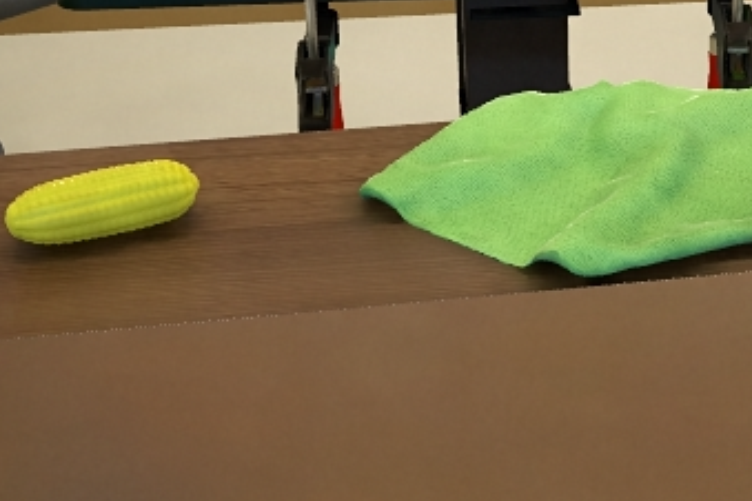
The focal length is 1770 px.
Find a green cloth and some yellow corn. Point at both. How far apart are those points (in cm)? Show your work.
Green cloth: pixel (513, 160), depth ≈ 92.8 cm
Yellow corn: pixel (58, 209), depth ≈ 85.8 cm
Difference in the image plane ≈ 22.1 cm
Depth difference = 92.8 - 85.8 = 7.0 cm
Distance = √(difference in the image plane² + depth difference²) = √(22.1² + 7.0²) = 23.2 cm
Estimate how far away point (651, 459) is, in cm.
50.0
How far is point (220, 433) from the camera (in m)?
0.514
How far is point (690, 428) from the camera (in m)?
0.513
